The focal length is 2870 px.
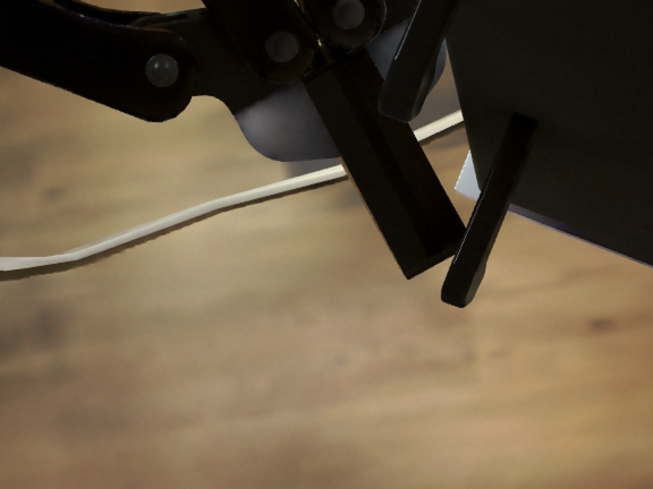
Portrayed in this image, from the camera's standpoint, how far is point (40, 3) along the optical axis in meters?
0.442

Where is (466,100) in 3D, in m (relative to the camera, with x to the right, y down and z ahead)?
(0.022, -0.023, 0.455)

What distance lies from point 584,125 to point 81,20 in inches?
3.12

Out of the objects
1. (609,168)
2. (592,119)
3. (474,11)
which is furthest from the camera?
(609,168)

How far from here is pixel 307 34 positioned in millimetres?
448

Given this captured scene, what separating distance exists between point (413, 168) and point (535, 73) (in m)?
0.045

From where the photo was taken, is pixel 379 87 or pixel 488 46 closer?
pixel 488 46

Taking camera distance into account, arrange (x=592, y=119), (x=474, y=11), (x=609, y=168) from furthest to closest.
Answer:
(x=609, y=168), (x=592, y=119), (x=474, y=11)

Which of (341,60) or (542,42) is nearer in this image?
(542,42)

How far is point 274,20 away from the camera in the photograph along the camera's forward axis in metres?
0.447

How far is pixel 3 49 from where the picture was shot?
442 mm

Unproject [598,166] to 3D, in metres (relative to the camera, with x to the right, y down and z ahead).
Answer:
(0.044, -0.013, 0.465)

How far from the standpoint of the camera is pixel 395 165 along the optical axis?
45.7 cm

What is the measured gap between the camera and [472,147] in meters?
0.491

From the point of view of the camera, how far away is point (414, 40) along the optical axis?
1.044 ft

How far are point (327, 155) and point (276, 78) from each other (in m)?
0.017

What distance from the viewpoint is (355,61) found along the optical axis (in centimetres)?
45.3

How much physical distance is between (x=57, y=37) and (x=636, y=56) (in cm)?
10.2

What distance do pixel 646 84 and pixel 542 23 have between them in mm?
20

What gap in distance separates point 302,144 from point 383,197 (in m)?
0.016

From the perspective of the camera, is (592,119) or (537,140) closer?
(592,119)

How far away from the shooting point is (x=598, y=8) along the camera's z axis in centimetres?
36.8

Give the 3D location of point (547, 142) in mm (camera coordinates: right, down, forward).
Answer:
(35, -17, 462)
